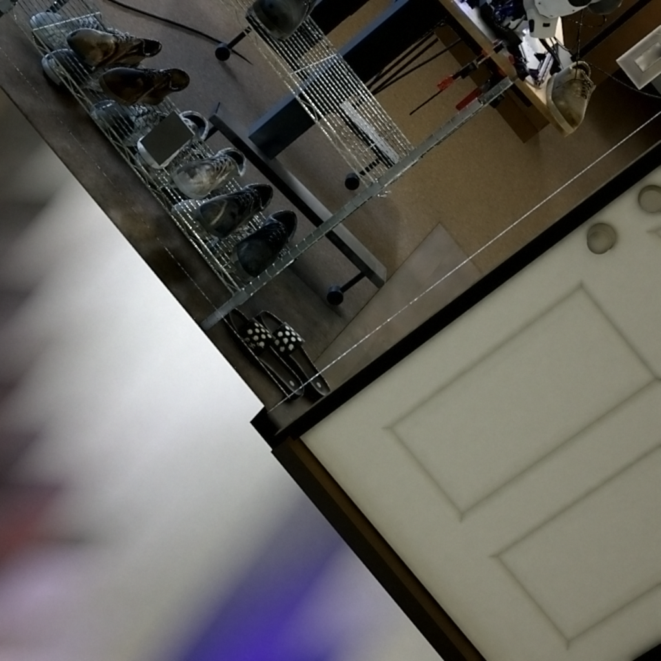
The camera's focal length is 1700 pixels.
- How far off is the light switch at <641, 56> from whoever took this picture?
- 3.65 m
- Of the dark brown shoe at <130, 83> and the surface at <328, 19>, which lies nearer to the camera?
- The dark brown shoe at <130, 83>
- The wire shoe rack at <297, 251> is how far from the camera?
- 4.01 m
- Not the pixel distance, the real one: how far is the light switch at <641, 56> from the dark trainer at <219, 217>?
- 1.09 m
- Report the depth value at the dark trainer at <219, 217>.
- 4.10 m
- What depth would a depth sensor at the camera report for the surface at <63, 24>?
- 4.40 m
